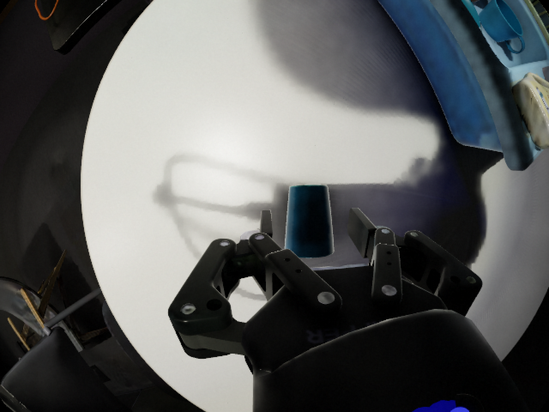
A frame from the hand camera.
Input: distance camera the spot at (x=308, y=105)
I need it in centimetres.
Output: 18.9 centimeters
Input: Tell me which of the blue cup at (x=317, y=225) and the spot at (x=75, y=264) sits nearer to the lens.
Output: The blue cup at (x=317, y=225)
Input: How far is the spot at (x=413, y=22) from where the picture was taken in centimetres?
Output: 14.6 centimeters
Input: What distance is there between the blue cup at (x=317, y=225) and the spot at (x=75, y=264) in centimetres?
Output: 195.5 centimeters
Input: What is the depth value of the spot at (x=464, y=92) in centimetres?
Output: 13.8 centimeters
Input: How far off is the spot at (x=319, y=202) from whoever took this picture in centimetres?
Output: 16.6 centimeters
